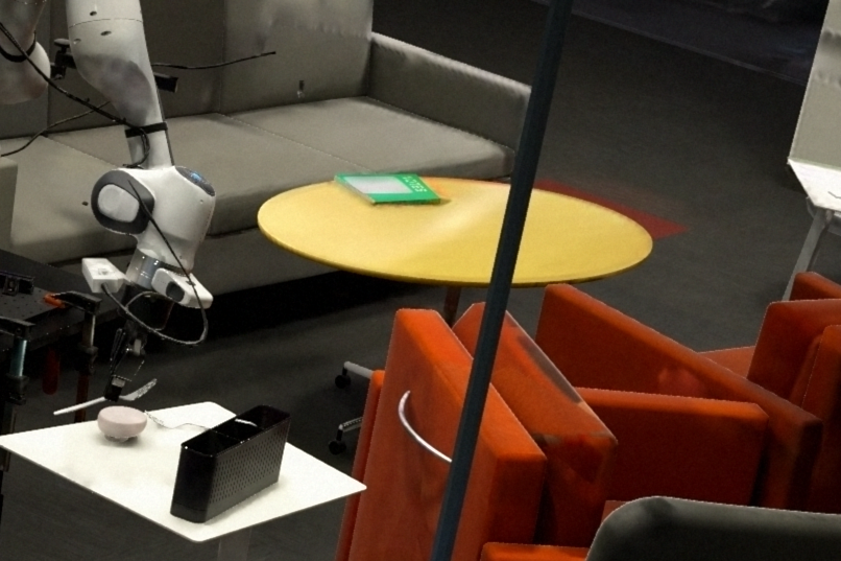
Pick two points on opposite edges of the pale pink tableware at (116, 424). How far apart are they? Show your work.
True span: about 7.7 cm
Opposite edges: (97, 424), (147, 424)
Span in pixels = 147 - 97 = 50 px
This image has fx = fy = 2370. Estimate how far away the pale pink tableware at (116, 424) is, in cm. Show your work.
Distance = focal length * true span / span in pixels = 2370 * 7.7 / 50 = 365.0 cm
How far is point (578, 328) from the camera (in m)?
5.095
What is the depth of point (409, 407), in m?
4.200
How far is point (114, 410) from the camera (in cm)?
374.6
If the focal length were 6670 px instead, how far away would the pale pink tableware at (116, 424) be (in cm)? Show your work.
Distance = focal length * true span / span in pixels = 6670 * 7.7 / 50 = 1027.2 cm
